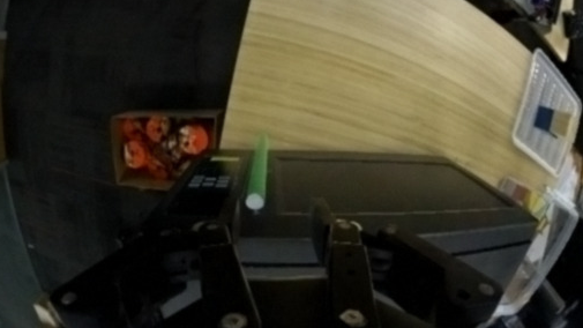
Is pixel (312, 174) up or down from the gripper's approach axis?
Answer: For pointing at pixel (312, 174), the required vertical shift in the tool frame is down.
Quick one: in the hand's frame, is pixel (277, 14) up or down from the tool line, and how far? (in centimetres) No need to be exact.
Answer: In the gripper's frame, the vertical correction needed to align with pixel (277, 14) is 20 centimetres up.
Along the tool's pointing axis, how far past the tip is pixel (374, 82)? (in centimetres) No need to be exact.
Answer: The gripper's remaining advance to be level with pixel (374, 82) is 27 centimetres.
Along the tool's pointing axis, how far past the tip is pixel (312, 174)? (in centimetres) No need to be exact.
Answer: The gripper's remaining advance to be level with pixel (312, 174) is 17 centimetres.
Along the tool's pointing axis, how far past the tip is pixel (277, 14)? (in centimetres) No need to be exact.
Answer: The gripper's remaining advance to be level with pixel (277, 14) is 26 centimetres.
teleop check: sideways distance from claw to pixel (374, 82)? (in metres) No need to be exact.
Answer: Laterally, pixel (374, 82) lies away from the gripper tips by 0.17 metres right.
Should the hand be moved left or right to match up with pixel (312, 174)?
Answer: To grasp pixel (312, 174), the jaws have to slide right.
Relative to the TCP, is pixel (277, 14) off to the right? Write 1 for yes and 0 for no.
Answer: 1
